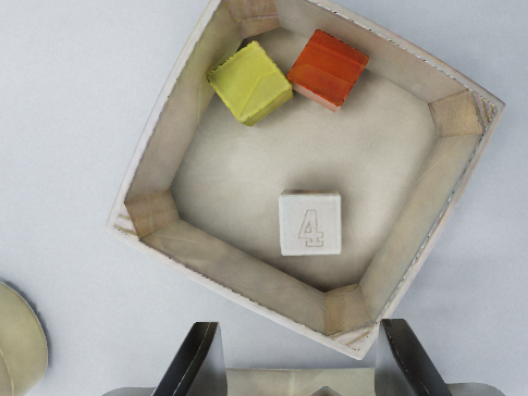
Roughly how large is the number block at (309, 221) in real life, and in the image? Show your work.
True size ≈ 3.3 cm
Edges: (309, 189), (310, 254)
Apparent size = sqrt((310 - 309)^2 + (254 - 189)^2) = 65 px
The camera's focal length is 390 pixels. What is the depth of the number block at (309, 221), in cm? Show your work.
Depth = focal length * true size / apparent size = 390 * 3.3 / 65 = 19.8 cm
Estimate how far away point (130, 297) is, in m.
0.230
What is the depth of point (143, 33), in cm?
19.5
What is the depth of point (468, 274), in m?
0.222
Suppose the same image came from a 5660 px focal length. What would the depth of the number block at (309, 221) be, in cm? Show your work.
Depth = focal length * true size / apparent size = 5660 * 3.3 / 65 = 287.4 cm
